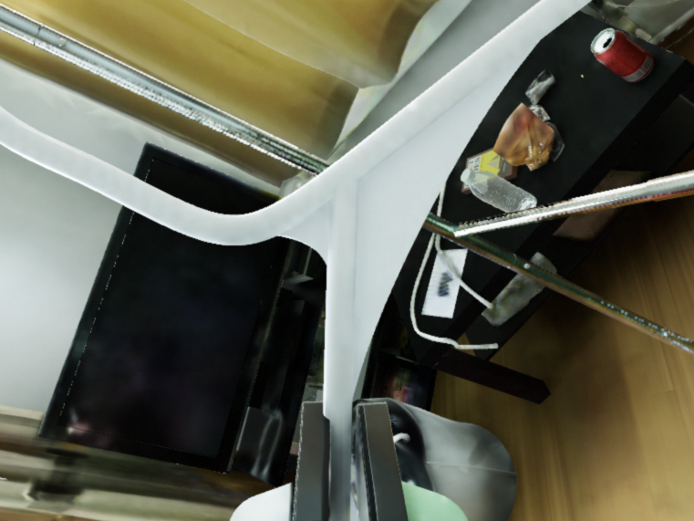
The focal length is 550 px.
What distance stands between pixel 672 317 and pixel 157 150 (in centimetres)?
159.4

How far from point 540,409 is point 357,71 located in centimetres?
111.8

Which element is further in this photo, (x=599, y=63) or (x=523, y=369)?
(x=523, y=369)

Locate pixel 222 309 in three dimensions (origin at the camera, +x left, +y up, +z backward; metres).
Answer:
(0.434, -0.170, -1.919)

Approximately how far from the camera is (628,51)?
1.102 meters

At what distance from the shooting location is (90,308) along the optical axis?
1712mm

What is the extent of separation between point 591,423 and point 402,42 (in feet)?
3.805

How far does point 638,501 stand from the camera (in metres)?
1.334

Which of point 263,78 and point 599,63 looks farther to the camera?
point 263,78

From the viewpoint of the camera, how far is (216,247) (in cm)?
192.0

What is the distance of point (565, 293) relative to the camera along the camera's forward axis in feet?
3.024

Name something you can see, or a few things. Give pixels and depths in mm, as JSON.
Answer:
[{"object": "clear water bottle", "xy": [513, 197], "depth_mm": 1256}, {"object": "white cord", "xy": [435, 339], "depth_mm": 1437}, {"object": "red soda can", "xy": [630, 55], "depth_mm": 1107}, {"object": "white coat hanger", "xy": [378, 224], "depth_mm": 124}, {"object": "orange snack bag", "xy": [524, 135], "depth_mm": 1287}]

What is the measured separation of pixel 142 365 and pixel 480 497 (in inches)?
42.95

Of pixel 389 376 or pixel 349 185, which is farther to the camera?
pixel 389 376

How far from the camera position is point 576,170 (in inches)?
48.27

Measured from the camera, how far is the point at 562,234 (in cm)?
149.3

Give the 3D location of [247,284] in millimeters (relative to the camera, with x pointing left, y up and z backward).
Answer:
(357, -83, -1967)

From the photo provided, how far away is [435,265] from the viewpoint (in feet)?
5.096
